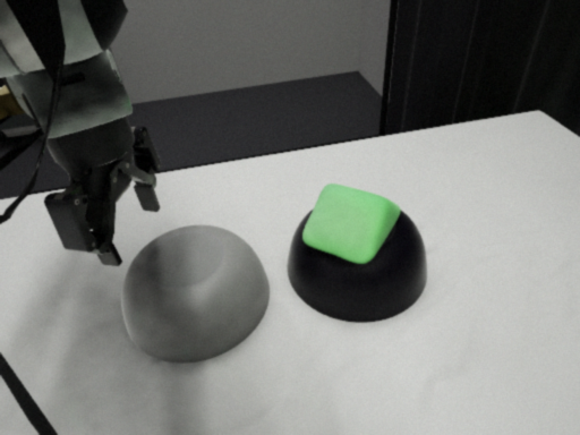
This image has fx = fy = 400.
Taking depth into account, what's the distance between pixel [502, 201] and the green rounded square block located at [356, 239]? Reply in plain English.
Going straight from pixel [502, 201] to the green rounded square block located at [356, 239] covers 29.5 centimeters.
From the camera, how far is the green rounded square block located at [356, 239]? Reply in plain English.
The depth of the green rounded square block located at [356, 239] is 39.8 centimeters.
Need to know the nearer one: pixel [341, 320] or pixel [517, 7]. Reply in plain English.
Between pixel [517, 7] and pixel [341, 320], the nearer to the camera turns out to be pixel [341, 320].
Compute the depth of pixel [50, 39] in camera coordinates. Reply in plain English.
Pixel [50, 39] sits 15.8 centimeters from the camera.
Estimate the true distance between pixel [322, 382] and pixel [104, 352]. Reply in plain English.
The straight-line distance between pixel [322, 382] and pixel [104, 352] is 23.2 centimeters.
